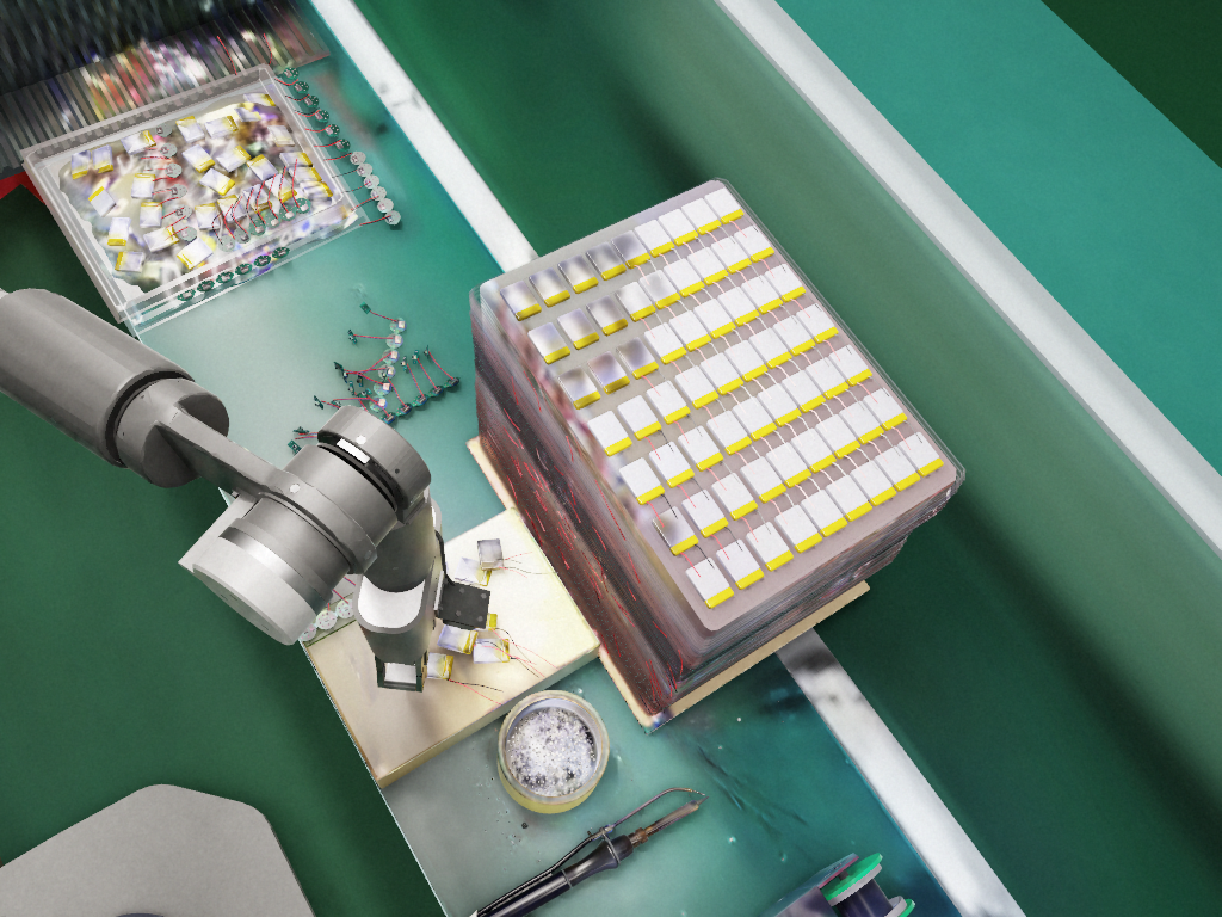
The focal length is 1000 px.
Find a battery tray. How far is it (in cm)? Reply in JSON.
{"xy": [849, 539], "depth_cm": 67.0}
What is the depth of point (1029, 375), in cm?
106.6
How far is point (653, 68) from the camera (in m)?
1.21
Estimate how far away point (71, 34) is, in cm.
106.4
